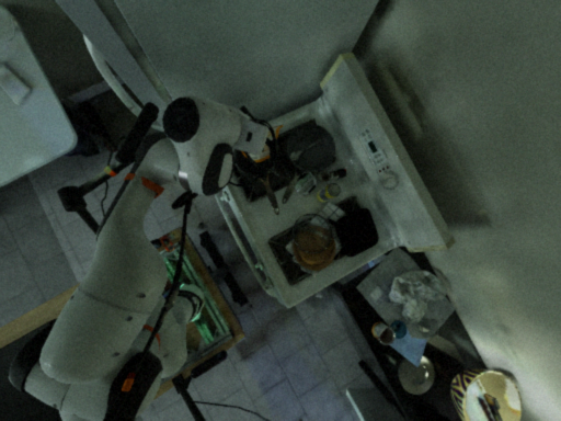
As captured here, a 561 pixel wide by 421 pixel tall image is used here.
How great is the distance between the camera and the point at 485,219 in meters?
0.831

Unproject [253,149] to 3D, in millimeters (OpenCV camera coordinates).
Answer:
(-58, -131, 493)

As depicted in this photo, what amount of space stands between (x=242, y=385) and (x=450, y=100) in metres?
2.126

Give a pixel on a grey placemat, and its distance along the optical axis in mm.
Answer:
(392,262), 1195 mm

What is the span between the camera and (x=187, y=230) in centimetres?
180.2

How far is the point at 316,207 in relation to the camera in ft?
3.303

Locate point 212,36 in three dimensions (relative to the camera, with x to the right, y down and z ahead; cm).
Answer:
(-15.7, -39.9, 52.6)

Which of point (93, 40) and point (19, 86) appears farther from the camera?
point (19, 86)

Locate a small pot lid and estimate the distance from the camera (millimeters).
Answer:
[419,376], 1123 millimeters

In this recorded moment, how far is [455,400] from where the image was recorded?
3.463ft

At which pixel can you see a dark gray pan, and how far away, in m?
(305, 162), 0.977 m

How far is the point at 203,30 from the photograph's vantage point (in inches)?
19.70

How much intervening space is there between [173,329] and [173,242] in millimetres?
489

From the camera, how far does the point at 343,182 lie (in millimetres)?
1034

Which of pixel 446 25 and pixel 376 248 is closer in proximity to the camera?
pixel 446 25

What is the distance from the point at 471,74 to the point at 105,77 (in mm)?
964

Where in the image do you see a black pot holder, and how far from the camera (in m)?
[352, 235], 0.966 m

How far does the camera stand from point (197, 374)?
1.003m

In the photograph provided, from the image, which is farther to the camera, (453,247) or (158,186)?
(453,247)

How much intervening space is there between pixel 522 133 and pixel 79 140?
7.724ft

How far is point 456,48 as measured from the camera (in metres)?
0.663

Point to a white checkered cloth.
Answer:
(331,209)

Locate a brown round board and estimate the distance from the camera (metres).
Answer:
[315,264], 0.929 metres
